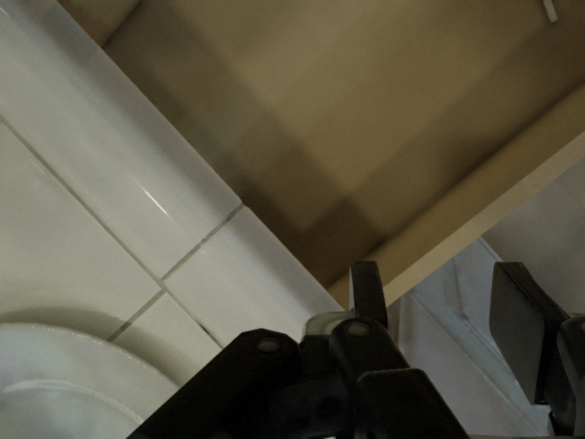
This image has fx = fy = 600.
Query: Give the depth of the spot at pixel (436, 141) relative to the camera.
[A] 30.4 cm [B] 21.3 cm [C] 43.5 cm [D] 62.3 cm
Result: [C]
Query: Which one is deeper in the image, the spot at pixel (420, 304) or the spot at pixel (423, 389)?
[A] the spot at pixel (423, 389) [B] the spot at pixel (420, 304)
Result: [B]
Query: Does the camera see the spot at pixel (449, 426) from a shorter distance than the spot at pixel (471, 6)?
[A] Yes [B] No
Result: [A]
Query: Is the spot at pixel (328, 410) nearer the camera than the spot at pixel (508, 252) is?
[A] Yes [B] No
Result: [A]
Query: Report the point-to-point distance between the spot at pixel (449, 426) and the spot at pixel (420, 304).
[A] 163.0 cm [B] 84.2 cm [C] 22.5 cm [D] 43.5 cm
Result: [D]
